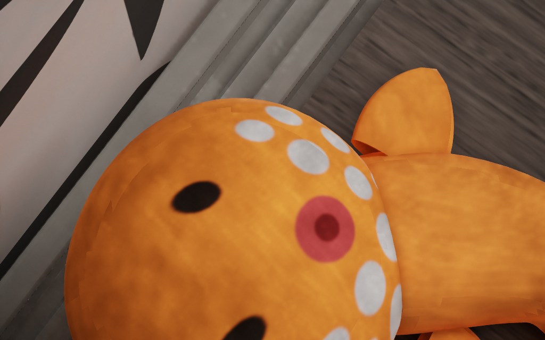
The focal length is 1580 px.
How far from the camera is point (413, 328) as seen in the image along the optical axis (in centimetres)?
56.7

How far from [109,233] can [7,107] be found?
0.055m

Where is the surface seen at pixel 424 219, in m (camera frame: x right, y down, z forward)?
(0.053, 0.017, 0.550)

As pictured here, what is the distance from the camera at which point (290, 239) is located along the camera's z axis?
0.520m

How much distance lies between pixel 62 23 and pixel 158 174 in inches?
2.38

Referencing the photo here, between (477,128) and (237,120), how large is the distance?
126 millimetres

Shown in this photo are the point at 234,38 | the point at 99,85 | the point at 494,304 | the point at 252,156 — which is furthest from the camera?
the point at 234,38

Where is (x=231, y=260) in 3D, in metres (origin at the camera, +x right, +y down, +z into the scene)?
(-0.013, 0.030, 0.517)

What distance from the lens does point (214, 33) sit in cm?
67.1

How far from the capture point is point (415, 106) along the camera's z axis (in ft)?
1.901

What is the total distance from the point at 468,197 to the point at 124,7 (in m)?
0.141

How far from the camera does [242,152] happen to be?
53.1 centimetres

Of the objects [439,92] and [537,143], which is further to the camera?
[537,143]

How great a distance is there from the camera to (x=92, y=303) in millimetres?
537

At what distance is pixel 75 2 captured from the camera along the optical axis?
1.684ft

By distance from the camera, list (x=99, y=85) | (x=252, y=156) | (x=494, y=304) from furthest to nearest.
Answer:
(x=99, y=85) → (x=494, y=304) → (x=252, y=156)

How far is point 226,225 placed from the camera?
0.519 meters

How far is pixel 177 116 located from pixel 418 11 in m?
0.131

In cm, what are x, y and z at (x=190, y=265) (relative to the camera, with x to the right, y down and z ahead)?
(-2.7, 3.1, 51.9)

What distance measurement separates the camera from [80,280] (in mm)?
543

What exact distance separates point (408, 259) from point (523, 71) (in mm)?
122

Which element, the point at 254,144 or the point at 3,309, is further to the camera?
the point at 3,309

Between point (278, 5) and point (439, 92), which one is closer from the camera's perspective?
point (439, 92)
